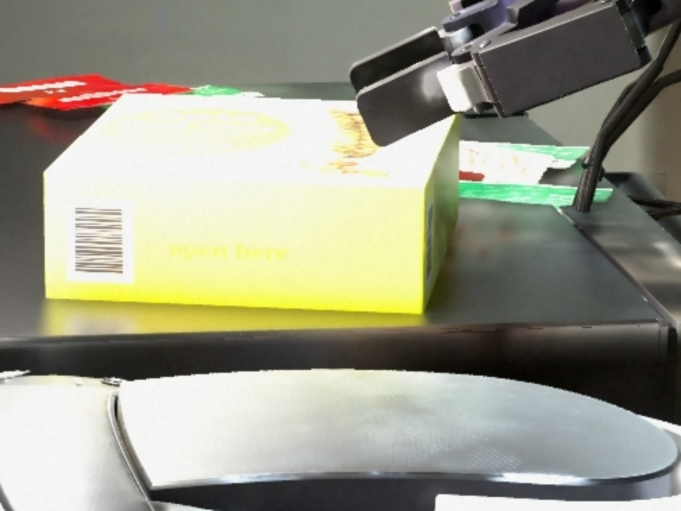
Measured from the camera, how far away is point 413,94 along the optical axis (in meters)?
1.12

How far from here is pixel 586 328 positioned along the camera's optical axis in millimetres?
1087

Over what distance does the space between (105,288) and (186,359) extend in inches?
2.22

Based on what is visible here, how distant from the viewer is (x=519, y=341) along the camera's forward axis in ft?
3.56

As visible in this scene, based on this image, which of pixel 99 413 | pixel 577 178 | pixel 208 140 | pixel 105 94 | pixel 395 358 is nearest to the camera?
pixel 99 413

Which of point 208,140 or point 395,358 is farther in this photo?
point 208,140

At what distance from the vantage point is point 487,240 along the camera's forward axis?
3.954 ft

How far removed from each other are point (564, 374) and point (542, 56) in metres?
0.11

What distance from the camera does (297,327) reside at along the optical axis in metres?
1.08

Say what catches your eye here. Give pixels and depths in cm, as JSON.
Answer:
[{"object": "yellow green box", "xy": [216, 159], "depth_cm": 112.3}]

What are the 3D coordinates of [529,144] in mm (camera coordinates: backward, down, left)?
(-1393, -49, -84)

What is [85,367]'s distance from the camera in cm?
106.2

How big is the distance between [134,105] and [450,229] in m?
0.13

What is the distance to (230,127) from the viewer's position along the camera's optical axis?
1.18 m

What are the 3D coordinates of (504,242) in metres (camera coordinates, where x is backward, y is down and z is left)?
(-1.203, -0.005, -0.063)

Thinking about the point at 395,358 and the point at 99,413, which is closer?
the point at 99,413

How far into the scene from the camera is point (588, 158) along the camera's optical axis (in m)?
1.26

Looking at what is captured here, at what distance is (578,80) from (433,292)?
9.8 cm
